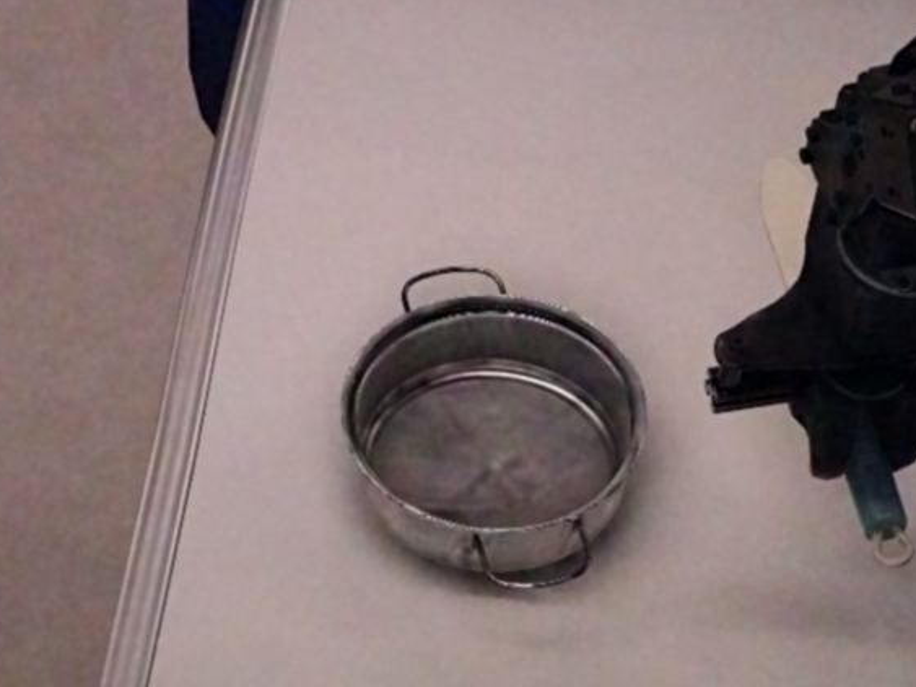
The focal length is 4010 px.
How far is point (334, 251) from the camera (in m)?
1.36
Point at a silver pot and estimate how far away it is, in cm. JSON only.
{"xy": [446, 472], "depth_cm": 129.4}
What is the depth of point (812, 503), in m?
1.29
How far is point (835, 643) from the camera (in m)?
1.25
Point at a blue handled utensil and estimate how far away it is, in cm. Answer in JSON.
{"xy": [881, 521], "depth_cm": 120.2}
